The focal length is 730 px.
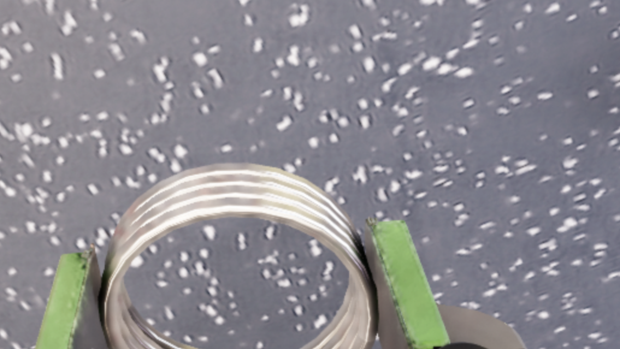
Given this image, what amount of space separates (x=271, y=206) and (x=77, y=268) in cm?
4.2

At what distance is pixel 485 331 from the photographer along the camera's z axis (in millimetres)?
133

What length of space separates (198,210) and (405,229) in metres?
0.043

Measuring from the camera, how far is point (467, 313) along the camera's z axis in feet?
0.447

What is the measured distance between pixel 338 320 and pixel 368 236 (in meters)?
0.027

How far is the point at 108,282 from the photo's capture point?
0.146 m

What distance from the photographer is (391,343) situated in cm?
14.4

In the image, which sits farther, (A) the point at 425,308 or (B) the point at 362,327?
(B) the point at 362,327

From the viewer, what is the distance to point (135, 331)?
0.546 ft

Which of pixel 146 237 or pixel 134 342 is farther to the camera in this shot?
pixel 134 342

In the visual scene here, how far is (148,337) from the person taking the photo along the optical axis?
0.173 metres

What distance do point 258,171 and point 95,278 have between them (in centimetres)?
4.1

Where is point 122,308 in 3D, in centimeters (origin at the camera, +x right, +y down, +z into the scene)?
(-4.2, 3.0, 16.2)

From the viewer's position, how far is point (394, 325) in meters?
0.139

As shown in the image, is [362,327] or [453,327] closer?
[453,327]

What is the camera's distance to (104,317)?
151 mm

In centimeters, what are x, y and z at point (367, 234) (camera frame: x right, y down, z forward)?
(1.1, 1.2, 15.8)
